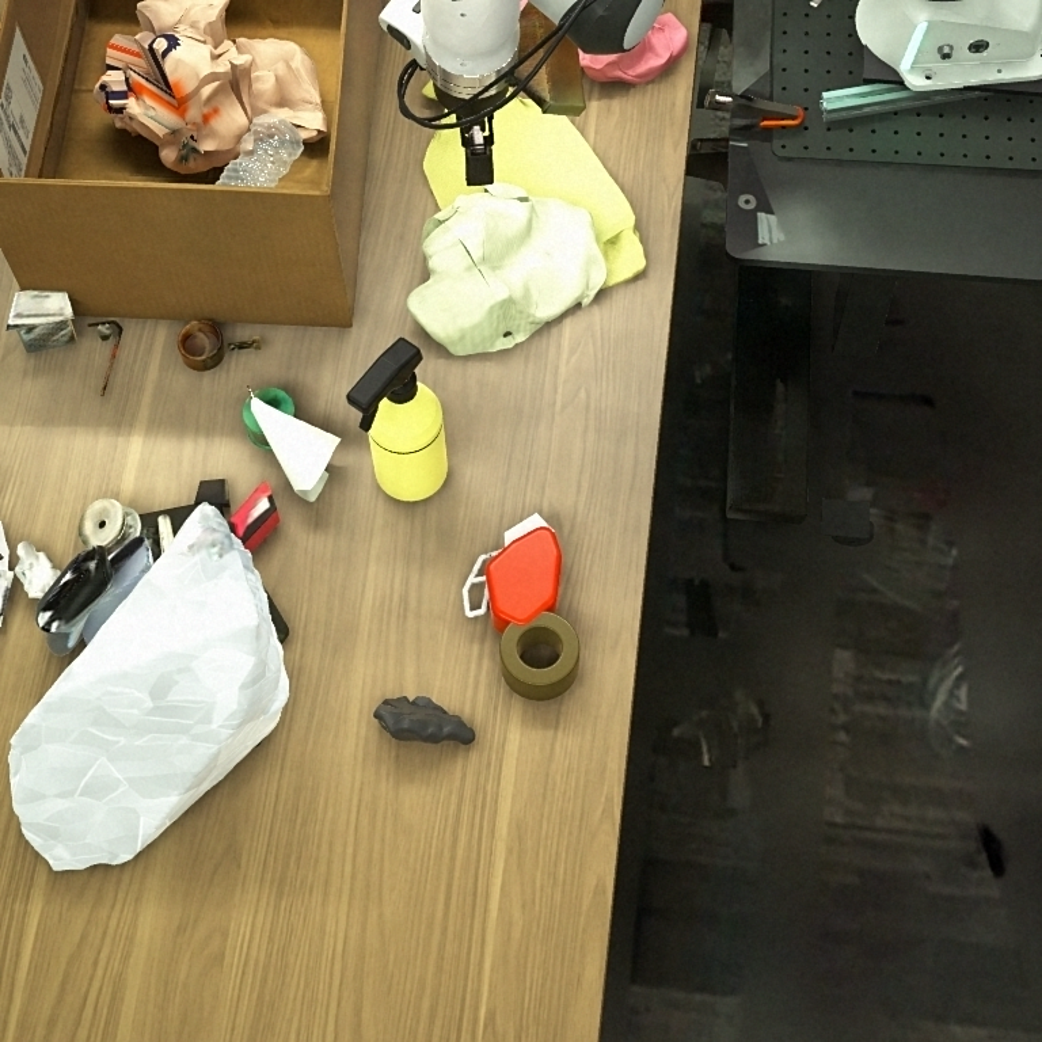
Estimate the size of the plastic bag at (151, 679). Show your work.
Real size ≈ 32.0 cm
Endpoints: (12, 804), (261, 581)
Size in pixels = sqrt((261 - 12)^2 + (804 - 581)^2) = 334 px
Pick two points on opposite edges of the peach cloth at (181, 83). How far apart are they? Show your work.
Real size ≈ 25.3 cm
Endpoints: (100, 105), (306, 51)
Size in pixels = sqrt((306 - 100)^2 + (105 - 51)^2) = 213 px
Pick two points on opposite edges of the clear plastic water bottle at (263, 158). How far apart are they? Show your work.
Real size ≈ 6.0 cm
Endpoints: (240, 145), (286, 172)
Size in pixels = sqrt((286 - 240)^2 + (172 - 145)^2) = 53 px
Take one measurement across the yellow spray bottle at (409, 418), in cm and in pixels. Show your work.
Real size ≈ 7.7 cm
Endpoints: (369, 434), (440, 407)
Size in pixels = sqrt((440 - 369)^2 + (434 - 407)^2) = 76 px
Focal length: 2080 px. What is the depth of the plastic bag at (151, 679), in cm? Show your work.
Distance = focal length * real size / size in pixels = 2080 * 32.0 / 334 = 199.3 cm
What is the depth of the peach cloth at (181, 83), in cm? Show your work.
Distance = focal length * real size / size in pixels = 2080 * 25.3 / 213 = 247.1 cm
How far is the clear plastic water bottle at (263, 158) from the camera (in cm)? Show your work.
Distance = focal length * real size / size in pixels = 2080 * 6.0 / 53 = 235.5 cm
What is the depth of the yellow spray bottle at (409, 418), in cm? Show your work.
Distance = focal length * real size / size in pixels = 2080 * 7.7 / 76 = 210.7 cm
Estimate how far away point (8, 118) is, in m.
2.148
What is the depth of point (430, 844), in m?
2.034
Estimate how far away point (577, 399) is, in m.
2.235
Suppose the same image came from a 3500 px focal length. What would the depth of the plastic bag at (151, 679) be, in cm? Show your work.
Distance = focal length * real size / size in pixels = 3500 * 32.0 / 334 = 335.3 cm
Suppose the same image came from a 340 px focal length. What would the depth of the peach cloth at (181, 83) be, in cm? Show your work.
Distance = focal length * real size / size in pixels = 340 * 25.3 / 213 = 40.4 cm
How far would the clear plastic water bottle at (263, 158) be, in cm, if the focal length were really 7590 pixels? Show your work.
Distance = focal length * real size / size in pixels = 7590 * 6.0 / 53 = 859.2 cm
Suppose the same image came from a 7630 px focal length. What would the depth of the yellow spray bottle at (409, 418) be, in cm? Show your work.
Distance = focal length * real size / size in pixels = 7630 * 7.7 / 76 = 773.0 cm
